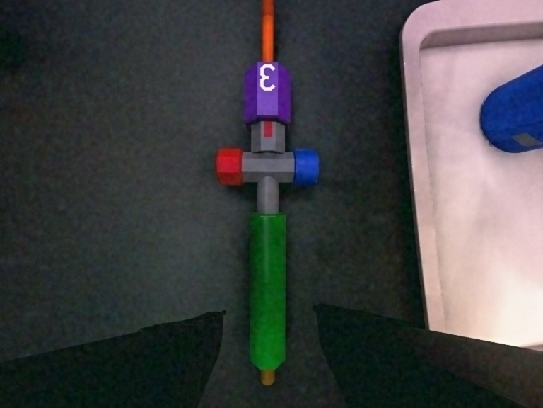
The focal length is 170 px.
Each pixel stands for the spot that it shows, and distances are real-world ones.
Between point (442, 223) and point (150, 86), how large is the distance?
0.200 metres

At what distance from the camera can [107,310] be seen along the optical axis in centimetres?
10.6

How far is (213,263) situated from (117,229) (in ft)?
0.204

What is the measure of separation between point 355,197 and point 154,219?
126mm

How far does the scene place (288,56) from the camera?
0.358ft

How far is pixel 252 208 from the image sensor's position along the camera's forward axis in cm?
10.9

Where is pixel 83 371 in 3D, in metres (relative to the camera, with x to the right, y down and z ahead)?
(-0.024, 0.021, 0.022)

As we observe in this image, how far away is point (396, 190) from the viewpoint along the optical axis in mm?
111

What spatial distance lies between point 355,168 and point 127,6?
0.172 meters

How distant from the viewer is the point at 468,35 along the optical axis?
0.342 ft

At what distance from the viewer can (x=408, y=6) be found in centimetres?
11.1

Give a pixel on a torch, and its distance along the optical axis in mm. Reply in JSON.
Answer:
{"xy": [266, 245], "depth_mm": 88}

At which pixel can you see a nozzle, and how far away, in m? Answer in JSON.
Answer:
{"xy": [273, 81], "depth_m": 0.084}

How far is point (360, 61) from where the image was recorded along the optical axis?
0.110 metres

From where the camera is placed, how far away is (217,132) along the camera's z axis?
108 millimetres

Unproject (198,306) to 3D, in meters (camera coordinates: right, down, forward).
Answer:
(-0.045, 0.063, 0.108)
